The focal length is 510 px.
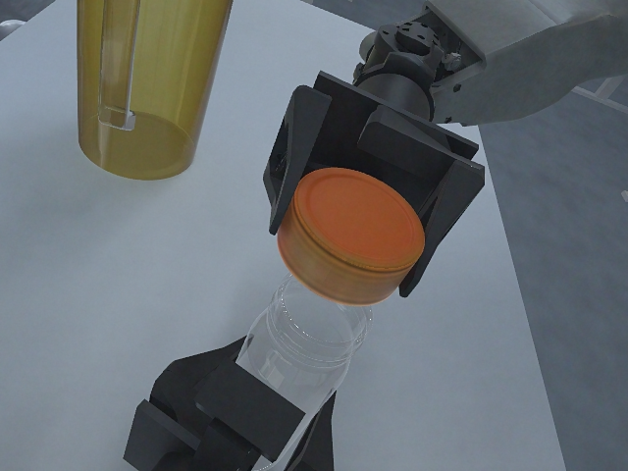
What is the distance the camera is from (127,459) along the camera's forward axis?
303 millimetres

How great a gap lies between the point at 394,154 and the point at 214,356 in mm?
163

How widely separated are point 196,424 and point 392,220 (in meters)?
0.150

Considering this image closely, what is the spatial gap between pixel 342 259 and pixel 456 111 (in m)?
0.226

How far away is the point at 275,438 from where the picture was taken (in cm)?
20.8

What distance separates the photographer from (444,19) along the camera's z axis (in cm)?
39.6

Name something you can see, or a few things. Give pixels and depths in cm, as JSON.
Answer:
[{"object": "orange cup lid", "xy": [350, 233], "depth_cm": 23.4}]

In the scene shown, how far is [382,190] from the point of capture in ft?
0.870

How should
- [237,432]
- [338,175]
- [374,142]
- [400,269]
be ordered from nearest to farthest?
[237,432]
[400,269]
[338,175]
[374,142]

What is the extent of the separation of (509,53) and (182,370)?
312 mm

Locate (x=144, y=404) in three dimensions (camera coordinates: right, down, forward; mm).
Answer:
(-89, 89, 266)

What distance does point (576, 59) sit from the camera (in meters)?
0.405

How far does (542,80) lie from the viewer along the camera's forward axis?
407mm

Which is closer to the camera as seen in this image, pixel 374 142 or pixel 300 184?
pixel 300 184

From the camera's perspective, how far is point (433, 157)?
279 mm

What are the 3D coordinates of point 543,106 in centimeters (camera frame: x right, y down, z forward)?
(19.7, -11.1, 43.6)

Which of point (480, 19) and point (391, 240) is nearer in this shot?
point (391, 240)

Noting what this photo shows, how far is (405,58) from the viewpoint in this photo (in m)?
0.336
